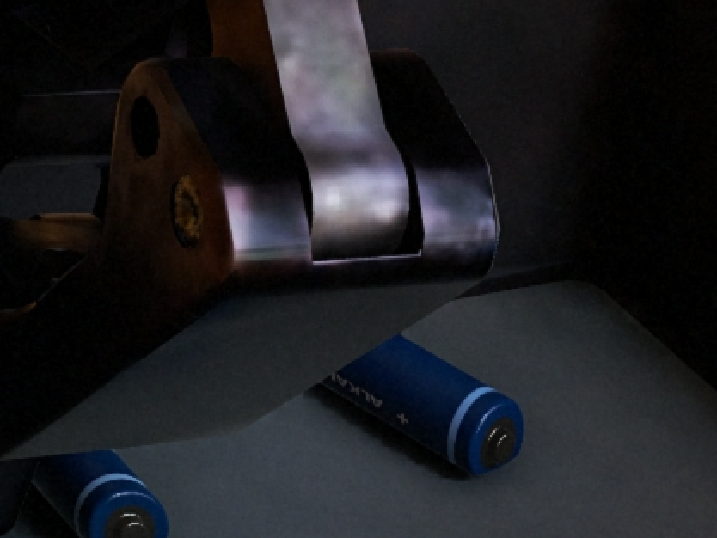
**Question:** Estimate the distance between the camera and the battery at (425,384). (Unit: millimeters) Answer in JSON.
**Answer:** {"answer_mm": 385}

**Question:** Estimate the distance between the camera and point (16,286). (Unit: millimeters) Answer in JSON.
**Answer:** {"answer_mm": 313}

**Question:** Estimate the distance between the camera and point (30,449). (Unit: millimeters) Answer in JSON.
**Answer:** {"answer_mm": 305}

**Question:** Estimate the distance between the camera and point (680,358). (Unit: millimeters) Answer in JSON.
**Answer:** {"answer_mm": 413}

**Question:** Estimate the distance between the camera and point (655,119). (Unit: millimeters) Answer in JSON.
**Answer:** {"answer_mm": 423}

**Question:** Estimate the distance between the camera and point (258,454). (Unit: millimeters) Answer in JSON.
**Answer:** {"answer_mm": 384}

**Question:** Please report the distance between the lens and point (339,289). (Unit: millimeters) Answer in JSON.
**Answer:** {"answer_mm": 271}

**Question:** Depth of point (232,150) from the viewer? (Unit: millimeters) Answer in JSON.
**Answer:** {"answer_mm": 266}

